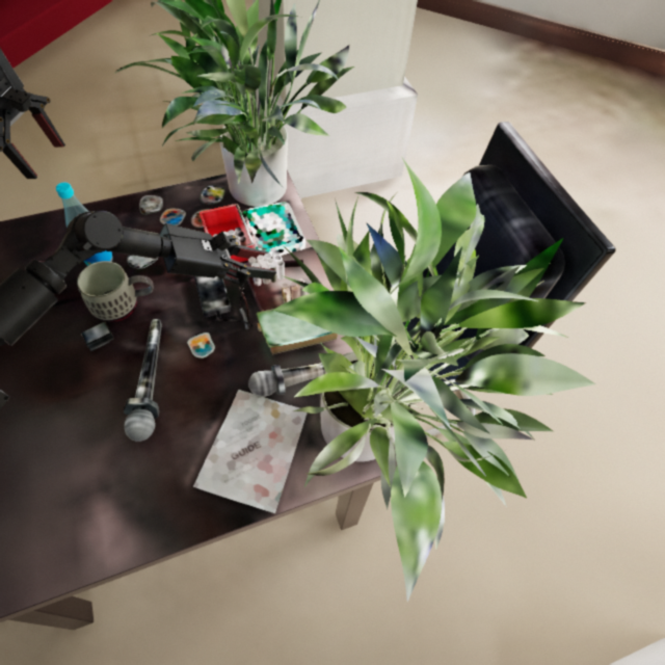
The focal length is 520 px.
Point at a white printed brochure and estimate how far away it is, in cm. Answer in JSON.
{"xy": [253, 443], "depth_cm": 99.4}
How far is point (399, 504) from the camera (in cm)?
60.5
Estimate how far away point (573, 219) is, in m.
1.102
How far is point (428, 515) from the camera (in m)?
0.621
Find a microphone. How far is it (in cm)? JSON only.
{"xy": [143, 429], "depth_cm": 94.8}
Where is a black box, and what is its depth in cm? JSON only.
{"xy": [209, 301], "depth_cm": 114.3}
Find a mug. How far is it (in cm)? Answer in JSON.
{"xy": [107, 304], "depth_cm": 107.1}
